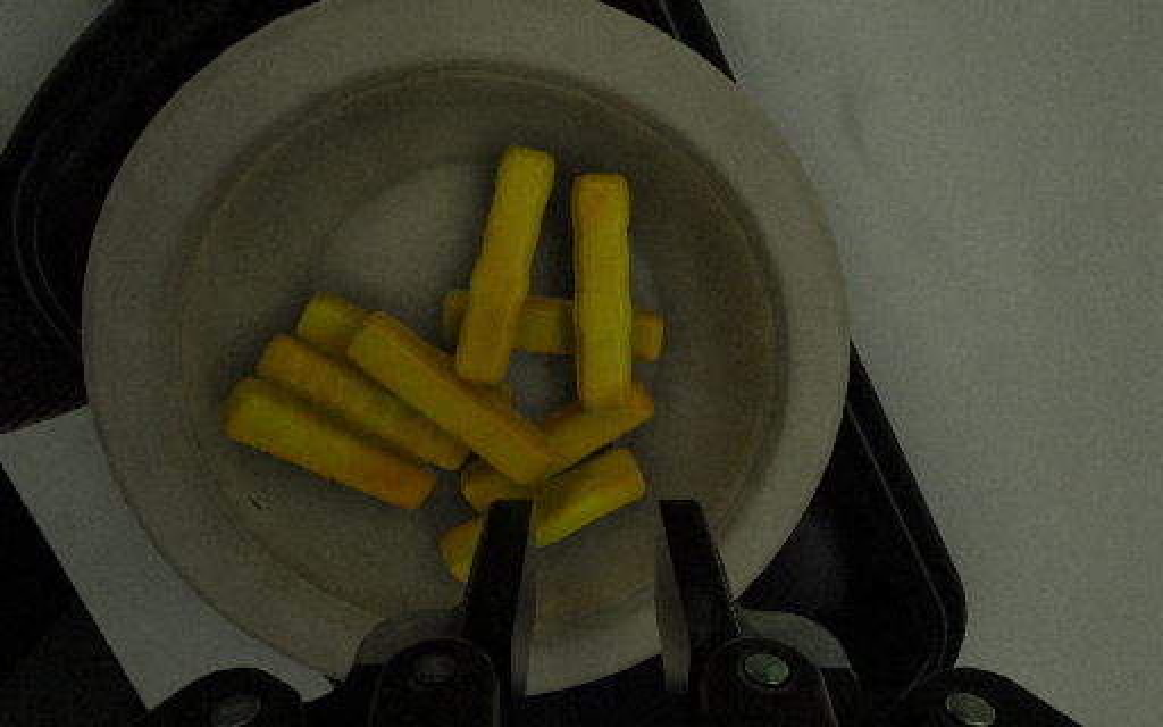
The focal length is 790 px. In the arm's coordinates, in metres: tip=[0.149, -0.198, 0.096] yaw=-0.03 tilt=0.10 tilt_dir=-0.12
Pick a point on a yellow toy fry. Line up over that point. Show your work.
Yellow toy fry: at (344, 448)
Going straight down, the gripper lands at: (557, 385)
Error right in the image ≈ -0.051 m
Error up in the image ≈ -0.006 m
Image right, in the arm's axes = (cos(yaw), sin(yaw)) = (cos(-0.03), sin(-0.03)) = (1.000, -0.030)
Image up, in the arm's axes = (-sin(yaw), cos(yaw)) = (0.030, 1.000)
Move = error right × image right + error up × image up = -0.051 × (1.000, -0.030) + (-0.006) × (0.030, 1.000) = (-0.051, -0.004) m
Goal = tip + move = (0.149, -0.198) + (-0.051, -0.004) = (0.098, -0.202) m
Length of the move = √((-0.051)² + (-0.004)²) = 0.051 m
Already lined up (within 0.02 m)? 0.051 ≥ 0.02, so no
